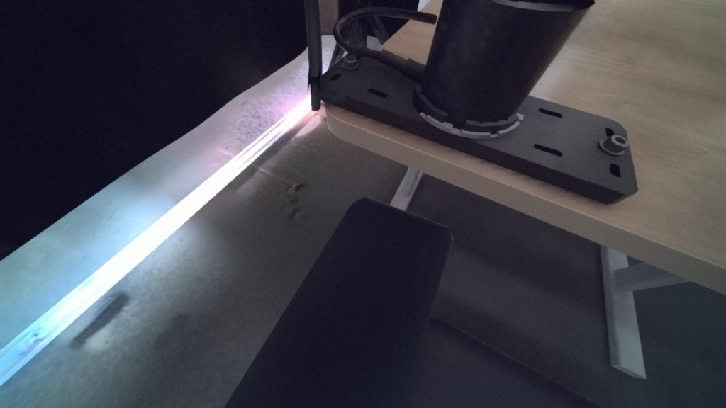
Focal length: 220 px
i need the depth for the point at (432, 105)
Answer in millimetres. 130 mm
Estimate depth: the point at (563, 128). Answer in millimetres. 138 mm
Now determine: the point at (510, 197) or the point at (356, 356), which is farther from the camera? The point at (510, 197)
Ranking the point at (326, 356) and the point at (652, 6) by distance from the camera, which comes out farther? The point at (652, 6)
